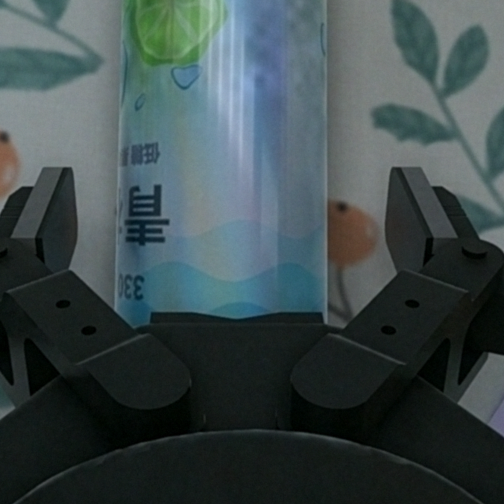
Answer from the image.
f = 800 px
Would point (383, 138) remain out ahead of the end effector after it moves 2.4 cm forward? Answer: Yes.
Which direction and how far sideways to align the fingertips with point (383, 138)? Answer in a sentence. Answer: With respect to the gripper tips, the lateral displacement of point (383, 138) is 2 in right.
